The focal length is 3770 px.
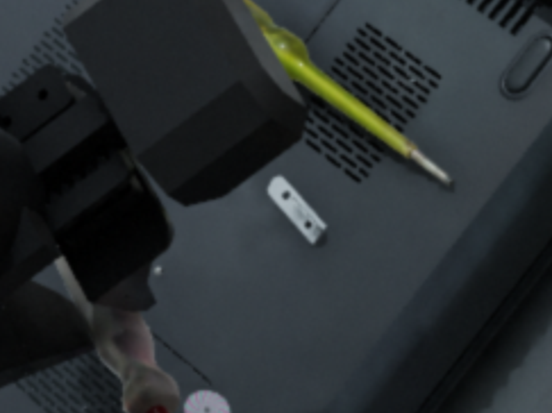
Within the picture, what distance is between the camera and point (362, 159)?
42.80 inches

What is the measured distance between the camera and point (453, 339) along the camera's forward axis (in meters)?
1.064

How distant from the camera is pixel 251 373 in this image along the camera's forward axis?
3.520ft

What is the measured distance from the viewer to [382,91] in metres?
1.093

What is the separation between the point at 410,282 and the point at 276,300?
1.69 inches

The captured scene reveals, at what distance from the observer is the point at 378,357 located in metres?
1.055

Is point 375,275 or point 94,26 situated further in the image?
point 375,275

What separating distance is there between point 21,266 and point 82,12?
0.068 metres

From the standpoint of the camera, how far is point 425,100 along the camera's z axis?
3.556 feet

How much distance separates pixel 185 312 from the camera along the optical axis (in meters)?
1.092

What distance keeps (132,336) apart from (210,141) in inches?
4.09

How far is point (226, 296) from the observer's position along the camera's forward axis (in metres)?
1.087

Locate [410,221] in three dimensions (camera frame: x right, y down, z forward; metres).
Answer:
(0.038, 0.004, 1.066)

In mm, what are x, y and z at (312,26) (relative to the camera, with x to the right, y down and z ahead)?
(11, -53, 1109)

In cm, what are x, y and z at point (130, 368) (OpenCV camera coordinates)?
(-4.0, 4.4, 102.7)

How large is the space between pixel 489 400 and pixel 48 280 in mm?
140

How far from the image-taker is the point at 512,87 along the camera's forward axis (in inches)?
41.89

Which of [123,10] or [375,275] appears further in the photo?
[375,275]

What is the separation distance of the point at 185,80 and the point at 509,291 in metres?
0.164

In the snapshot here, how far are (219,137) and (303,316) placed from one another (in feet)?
0.455
